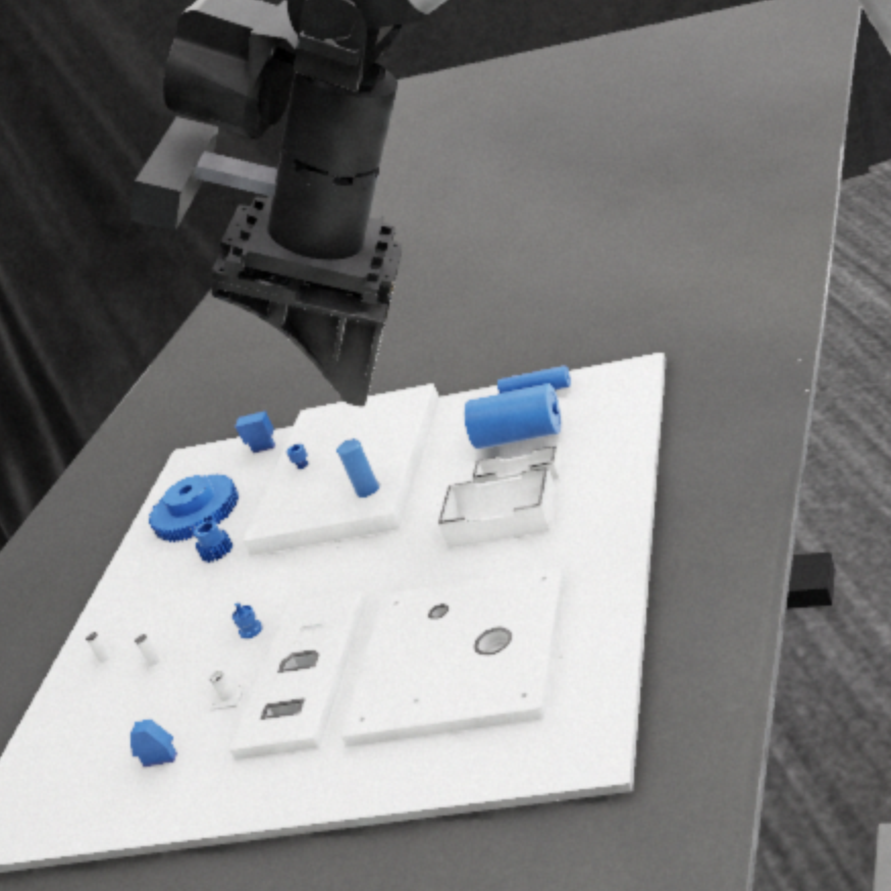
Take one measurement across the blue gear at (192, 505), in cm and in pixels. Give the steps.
Actual size ≈ 6.2 cm
Endpoints: (152, 527), (234, 483)
Size in pixels = √((234 − 152)² + (527 − 483)²) = 93 px
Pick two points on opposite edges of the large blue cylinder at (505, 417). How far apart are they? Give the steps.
Actual size ≈ 6.4 cm
Endpoints: (464, 426), (560, 407)
Size in pixels = √((560 − 464)² + (426 − 407)²) = 98 px
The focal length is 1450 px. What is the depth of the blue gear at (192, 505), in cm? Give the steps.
Depth = focal length × actual size ÷ size in pixels = 1450 × 6.2 ÷ 93 = 96.7 cm
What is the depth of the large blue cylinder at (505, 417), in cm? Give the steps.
Depth = focal length × actual size ÷ size in pixels = 1450 × 6.4 ÷ 98 = 94.7 cm
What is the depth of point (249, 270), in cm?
83.1
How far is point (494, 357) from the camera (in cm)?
108.9
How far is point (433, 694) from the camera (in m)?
0.761
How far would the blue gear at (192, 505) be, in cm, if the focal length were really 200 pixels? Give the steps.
Depth = focal length × actual size ÷ size in pixels = 200 × 6.2 ÷ 93 = 13.3 cm
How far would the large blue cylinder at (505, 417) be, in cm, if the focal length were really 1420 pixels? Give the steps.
Depth = focal length × actual size ÷ size in pixels = 1420 × 6.4 ÷ 98 = 92.7 cm
